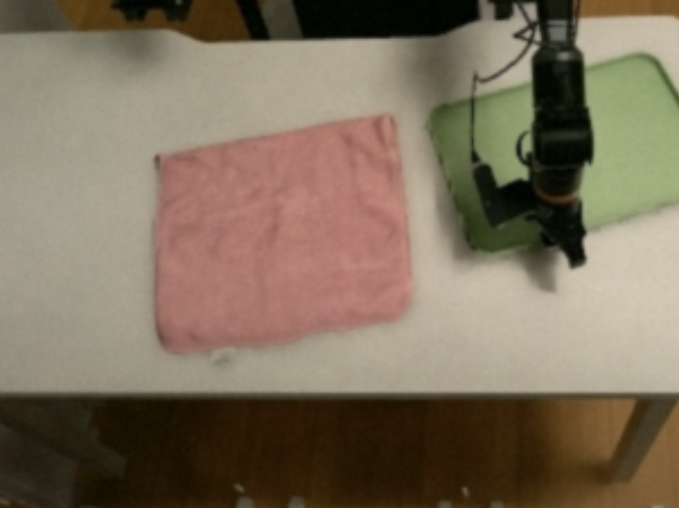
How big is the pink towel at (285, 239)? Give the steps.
True size ~ 34.4 cm
Opposite edges: (155, 264), (407, 216)
Size in the image = sqrt((407 - 155)**2 + (264 - 216)**2) = 257 px
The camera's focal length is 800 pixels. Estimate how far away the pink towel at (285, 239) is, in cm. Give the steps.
Depth = focal length * true size / size in the image = 800 * 34.4 / 257 = 107.1 cm
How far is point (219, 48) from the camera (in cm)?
130.4
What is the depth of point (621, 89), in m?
1.206
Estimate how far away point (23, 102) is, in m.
1.266
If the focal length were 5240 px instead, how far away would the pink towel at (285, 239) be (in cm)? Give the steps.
Depth = focal length * true size / size in the image = 5240 * 34.4 / 257 = 701.4 cm
